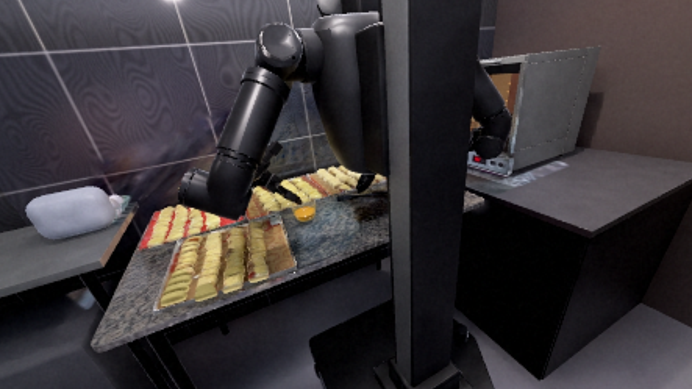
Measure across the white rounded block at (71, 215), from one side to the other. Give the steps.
Real size ≈ 14.7 cm
Opposite edges: (65, 190), (76, 234)
Size in the image = √((76 − 65)² + (234 − 190)²) = 45 px
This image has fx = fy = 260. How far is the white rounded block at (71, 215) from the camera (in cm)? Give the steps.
Distance = focal length × real size / size in the image = 260 × 14.7 / 45 = 84.9 cm
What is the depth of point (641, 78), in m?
1.183
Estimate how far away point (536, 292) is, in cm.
101.6
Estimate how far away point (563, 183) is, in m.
1.076
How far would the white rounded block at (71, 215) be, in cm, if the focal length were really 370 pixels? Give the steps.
Distance = focal length × real size / size in the image = 370 × 14.7 / 45 = 120.9 cm
